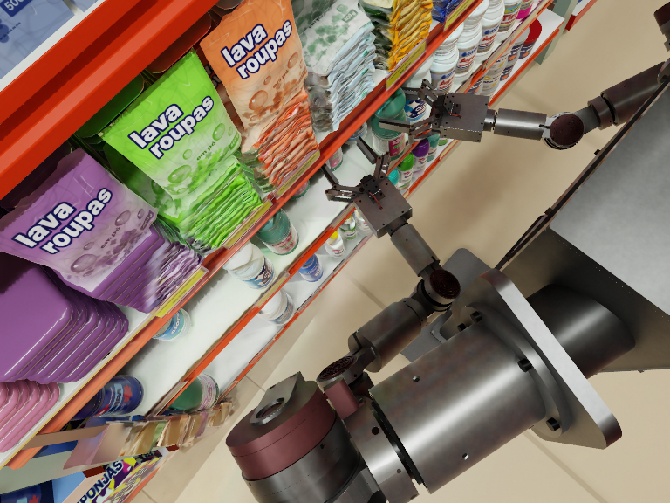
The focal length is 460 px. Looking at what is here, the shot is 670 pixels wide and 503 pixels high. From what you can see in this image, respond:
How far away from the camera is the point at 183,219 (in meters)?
0.617

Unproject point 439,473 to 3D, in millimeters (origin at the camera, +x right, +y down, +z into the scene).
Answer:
(86, 183, 379)

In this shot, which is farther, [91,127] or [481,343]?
[91,127]

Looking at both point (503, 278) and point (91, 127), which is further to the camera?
point (91, 127)

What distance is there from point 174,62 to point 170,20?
298mm

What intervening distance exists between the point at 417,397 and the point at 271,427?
12.4 centimetres

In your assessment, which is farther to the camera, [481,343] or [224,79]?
[224,79]

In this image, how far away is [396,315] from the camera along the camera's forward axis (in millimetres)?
760

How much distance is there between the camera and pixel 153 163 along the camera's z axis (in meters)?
0.517

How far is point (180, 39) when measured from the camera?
0.667 meters

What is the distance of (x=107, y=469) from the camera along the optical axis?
48.65 inches

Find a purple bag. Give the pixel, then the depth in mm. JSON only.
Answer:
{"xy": [167, 253], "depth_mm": 650}

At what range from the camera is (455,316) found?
0.525m

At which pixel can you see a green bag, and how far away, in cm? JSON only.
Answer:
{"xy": [213, 240], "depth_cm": 72.4}

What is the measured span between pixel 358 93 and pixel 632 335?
1.777 ft

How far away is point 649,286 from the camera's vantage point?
0.351m

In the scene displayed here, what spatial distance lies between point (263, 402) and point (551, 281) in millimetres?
301

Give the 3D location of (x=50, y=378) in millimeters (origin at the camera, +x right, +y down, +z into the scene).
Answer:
(-392, 175, 635)

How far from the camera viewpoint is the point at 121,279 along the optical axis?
0.608 meters
